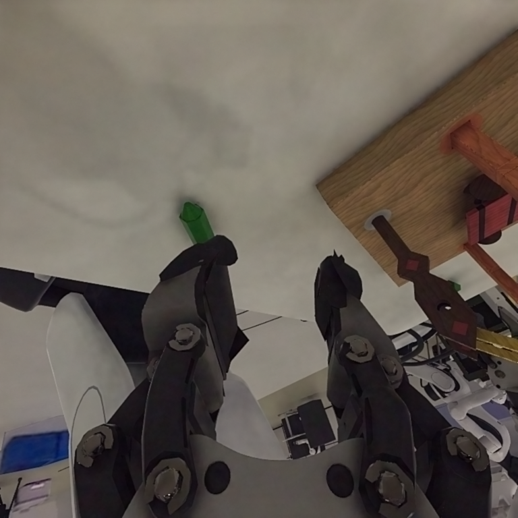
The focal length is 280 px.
> What lateral offset do the fingertips have to make up to be aligned with the green hexagonal block?
a: left by 6 cm
b: right by 6 cm
a
> What lateral offset do the fingertips have to make up to be aligned with the spot at pixel (218, 22)?
a: left by 3 cm
b: right by 3 cm
a
> What lateral offset do the fingertips have to make up to be aligned with the curved orange beam at (485, 151)?
a: right by 12 cm
b: left by 12 cm
a
> What lateral offset do the fingertips have to make up to be aligned with the post at (455, 326)?
a: right by 12 cm
b: left by 12 cm
a
> What lateral offset do the fingertips have to make up to be aligned with the curved rod at (490, 349)?
a: left by 19 cm
b: right by 19 cm
b
> What lateral offset do the fingertips have to make up to be aligned with the spot at pixel (499, 156)?
a: left by 13 cm
b: right by 13 cm
b
> gripper to the spot at pixel (14, 17): go left or go right?
a: left
b: right
a
